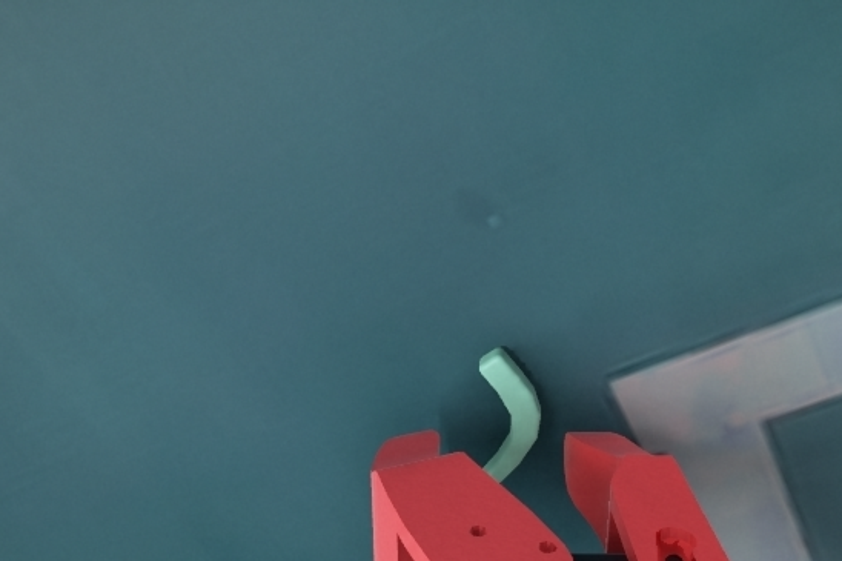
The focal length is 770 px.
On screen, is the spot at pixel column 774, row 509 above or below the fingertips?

below

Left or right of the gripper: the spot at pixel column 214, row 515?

left

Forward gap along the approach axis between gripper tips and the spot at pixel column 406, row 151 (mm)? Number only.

6

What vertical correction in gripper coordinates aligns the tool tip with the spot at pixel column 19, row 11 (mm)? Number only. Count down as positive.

-77

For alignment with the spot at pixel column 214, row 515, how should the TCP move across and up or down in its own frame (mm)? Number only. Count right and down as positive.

(-59, 27)

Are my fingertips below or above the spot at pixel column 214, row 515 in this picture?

above

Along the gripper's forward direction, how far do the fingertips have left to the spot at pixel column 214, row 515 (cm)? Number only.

1.7

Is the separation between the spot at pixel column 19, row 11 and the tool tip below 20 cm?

yes

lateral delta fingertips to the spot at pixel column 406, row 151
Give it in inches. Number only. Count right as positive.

-0.6

